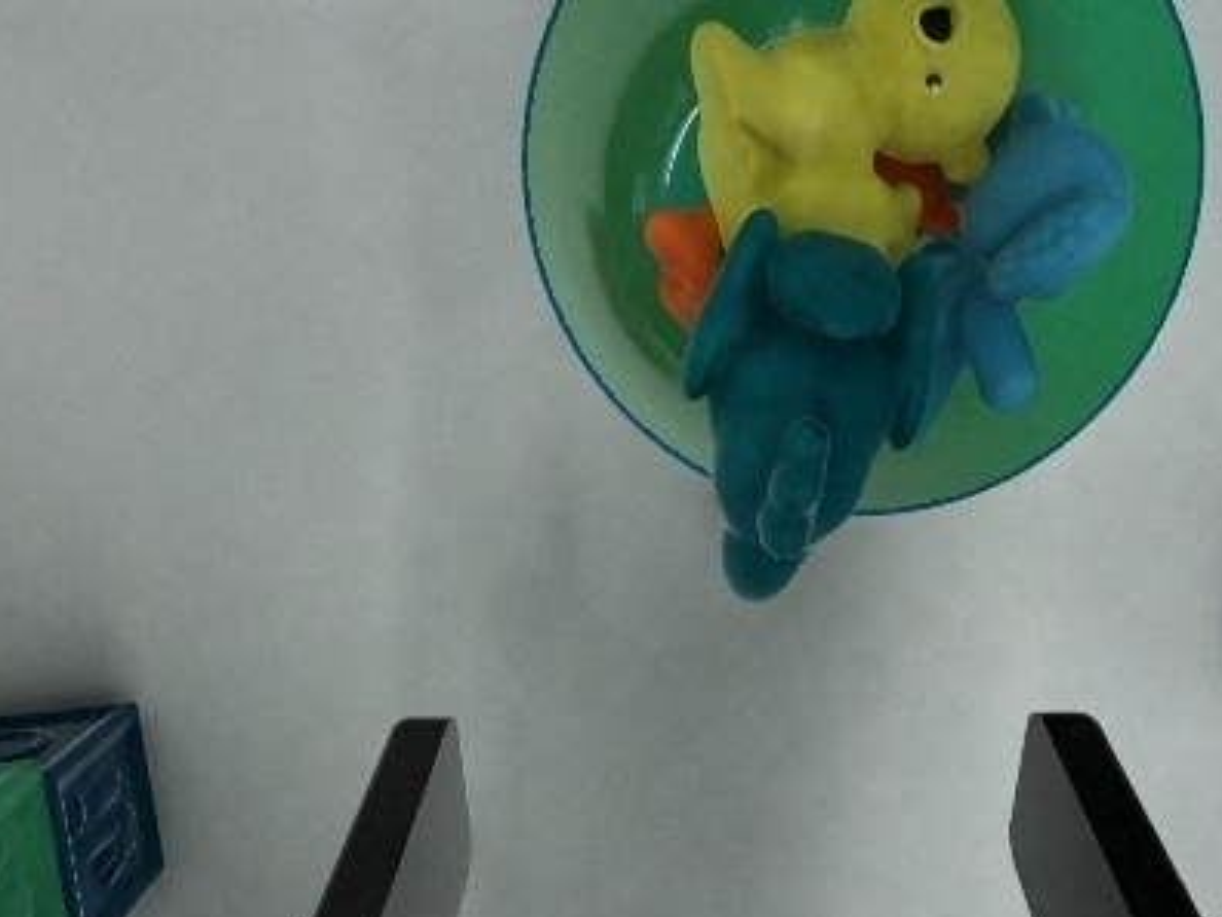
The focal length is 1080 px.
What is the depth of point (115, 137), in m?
0.297
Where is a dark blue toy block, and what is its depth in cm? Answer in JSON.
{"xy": [94, 810], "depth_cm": 28.8}
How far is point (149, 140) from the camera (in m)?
0.298
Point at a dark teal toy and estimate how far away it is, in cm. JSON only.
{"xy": [825, 368], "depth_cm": 21.6}
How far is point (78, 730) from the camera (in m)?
0.301
